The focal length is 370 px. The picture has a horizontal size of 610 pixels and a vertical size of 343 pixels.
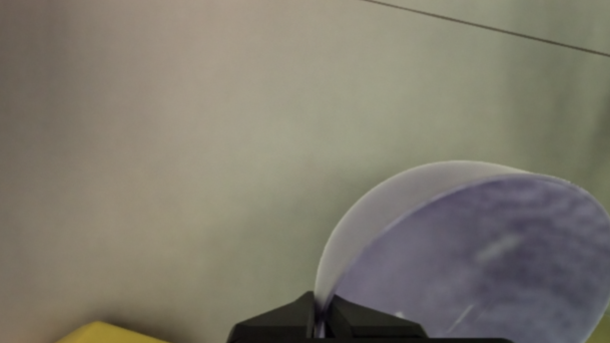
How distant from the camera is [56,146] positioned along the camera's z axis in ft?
0.555

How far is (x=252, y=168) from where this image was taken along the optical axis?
0.193m

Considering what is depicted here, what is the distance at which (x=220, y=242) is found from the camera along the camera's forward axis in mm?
206

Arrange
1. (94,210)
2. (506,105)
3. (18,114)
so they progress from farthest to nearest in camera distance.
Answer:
(506,105), (94,210), (18,114)

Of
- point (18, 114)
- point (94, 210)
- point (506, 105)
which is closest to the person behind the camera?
point (18, 114)

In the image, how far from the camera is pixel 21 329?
20.2cm

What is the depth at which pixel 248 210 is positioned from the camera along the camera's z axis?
20.2cm

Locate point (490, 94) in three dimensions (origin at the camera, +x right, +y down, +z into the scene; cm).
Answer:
(10.2, -4.2, 20.4)

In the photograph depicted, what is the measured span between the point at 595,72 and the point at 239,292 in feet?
0.795

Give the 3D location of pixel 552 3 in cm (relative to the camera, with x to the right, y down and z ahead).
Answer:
(12.7, -8.7, 19.1)

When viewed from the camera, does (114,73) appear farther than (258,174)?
No

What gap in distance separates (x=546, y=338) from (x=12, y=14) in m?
0.275

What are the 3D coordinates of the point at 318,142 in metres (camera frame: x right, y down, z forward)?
(0.007, -0.015, 0.194)

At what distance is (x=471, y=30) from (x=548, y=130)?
8.4 cm

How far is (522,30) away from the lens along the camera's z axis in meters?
0.193

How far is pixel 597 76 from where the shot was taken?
21.3 centimetres

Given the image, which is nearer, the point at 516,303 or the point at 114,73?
the point at 114,73

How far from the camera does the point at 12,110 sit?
160 millimetres

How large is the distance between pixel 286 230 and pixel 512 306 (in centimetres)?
12.7

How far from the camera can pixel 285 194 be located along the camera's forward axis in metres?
0.202

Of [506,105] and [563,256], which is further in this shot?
[506,105]

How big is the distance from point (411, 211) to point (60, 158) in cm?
15.7

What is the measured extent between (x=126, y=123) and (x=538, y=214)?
0.644ft
